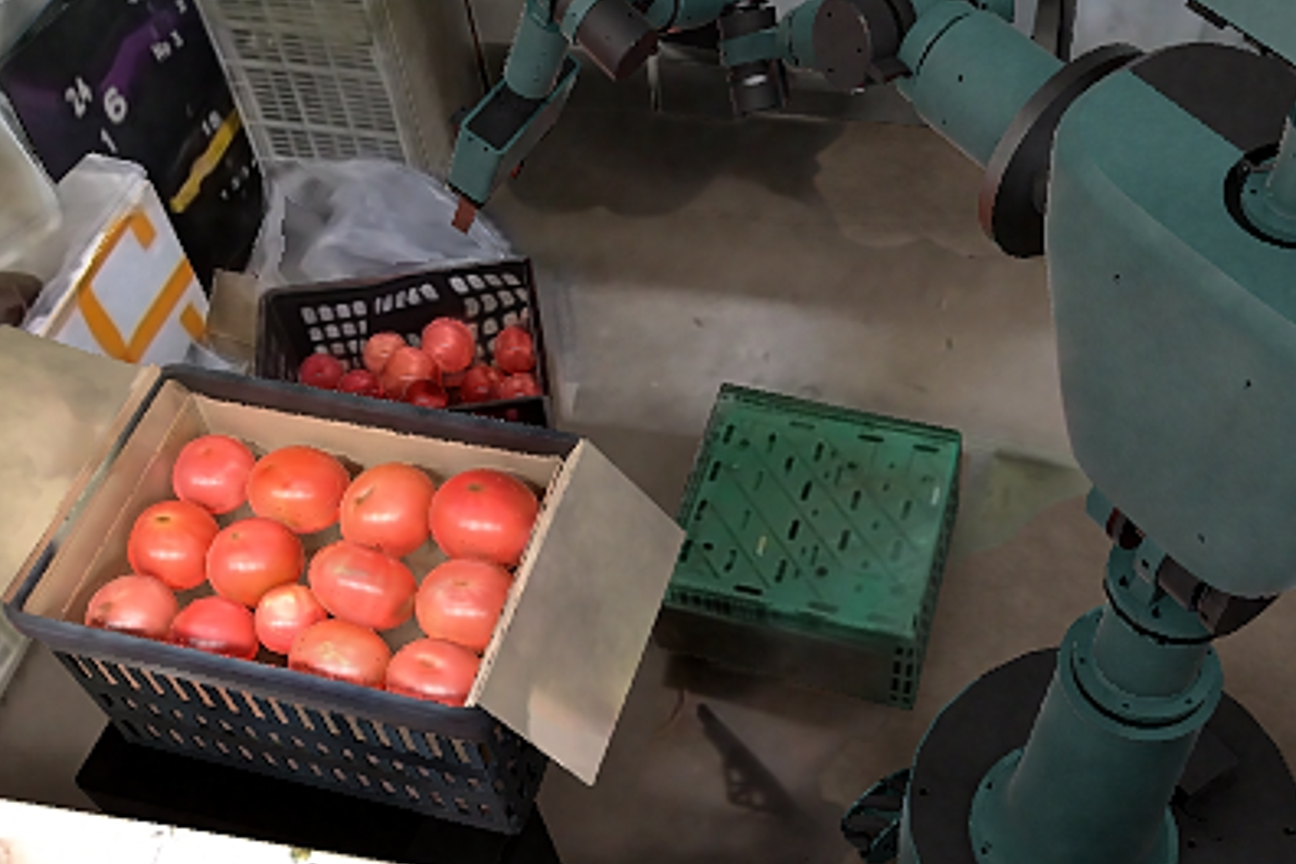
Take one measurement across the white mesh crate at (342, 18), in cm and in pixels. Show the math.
Physical size ≈ 47.5 cm
Edge pixels: (225, 84), (464, 4)
Size in the image = sqrt((464 - 225)^2 + (84 - 4)^2) = 252 px
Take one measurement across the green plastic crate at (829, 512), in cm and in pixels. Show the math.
Physical size ≈ 44.3 cm
Edge pixels: (779, 677), (840, 406)
Size in the image = sqrt((840 - 779)^2 + (677 - 406)^2) = 278 px
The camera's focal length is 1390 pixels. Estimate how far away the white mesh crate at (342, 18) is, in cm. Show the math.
Distance from the camera = focal length * physical size / size in the image = 1390 * 47.5 / 252 = 262.0 cm
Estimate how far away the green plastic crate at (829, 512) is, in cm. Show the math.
Distance from the camera = focal length * physical size / size in the image = 1390 * 44.3 / 278 = 221.5 cm
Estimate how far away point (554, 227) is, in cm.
276.0
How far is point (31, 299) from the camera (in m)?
2.15
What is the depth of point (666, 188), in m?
2.81
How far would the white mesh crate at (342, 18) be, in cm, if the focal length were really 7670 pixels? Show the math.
Distance from the camera = focal length * physical size / size in the image = 7670 * 47.5 / 252 = 1445.7 cm
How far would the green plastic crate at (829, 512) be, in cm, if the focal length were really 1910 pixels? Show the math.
Distance from the camera = focal length * physical size / size in the image = 1910 * 44.3 / 278 = 304.4 cm
